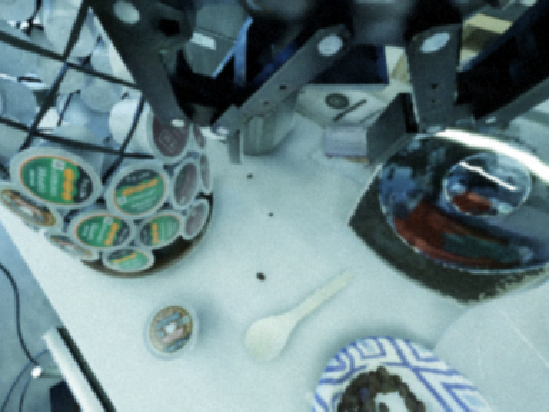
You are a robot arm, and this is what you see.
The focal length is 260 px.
[request] Which has the larger distance to the camera, the spot at (333,2) or the coffee pod located at (180,325)?
[reply] The coffee pod located at (180,325) lies farther out.
[request] What's nearer the camera in this picture, the spot at (528,138) or the striped dish located at (423,366)?
[reply] I'd say the spot at (528,138).
[request] dist the spot at (511,149) to the spot at (383,179)?
[reply] Around 7.8 cm.
[request] How far is the spot at (511,149) from where the picture was taken?
[reply] It's 20.1 cm away.
[request] From this vantage point, how far off is the spot at (180,65)?
[reply] It's about 10.5 cm away.
[request] What is the depth value of the spot at (518,10)?
[reply] 29.3 cm from the camera.
[request] Roughly how far is the striped dish located at (423,366) from the coffee pod located at (180,325) in the actual scene?
[reply] Best guess: 22.4 cm.
[request] If I drew a straight line from the spot at (243,53) to the spot at (333,2), how long would it be?
[reply] Around 3.8 cm.
